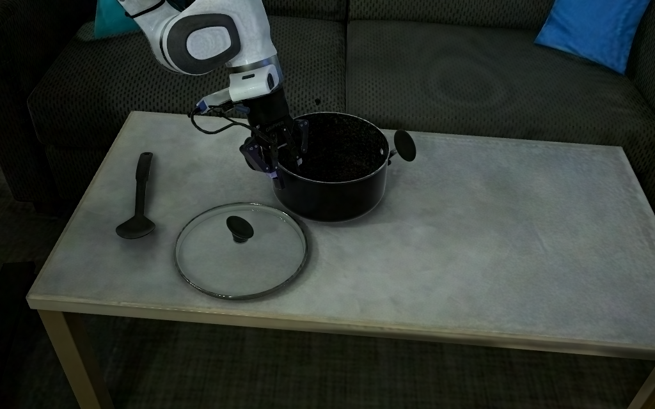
The range from the camera to the black spoon seen at (136,229) is 112.8cm.
Comparing the point at (11,138) and the point at (537,257), the smaller distance from the camera belongs to the point at (537,257).
The clear glass pot lid seen at (210,256) sits 104.6cm from the camera.
The clear glass pot lid seen at (210,256) and the black spoon seen at (136,229) are 17.8cm apart.
The range from the camera to the point at (636,277) is 109.0cm.
The distance from the camera to the point at (439,216) is 119.1cm.
The direct distance between the point at (11,138) and the point at (532,299) works out to 131.2cm.
The z-distance from the camera to the point at (532,299) is 104.3cm.
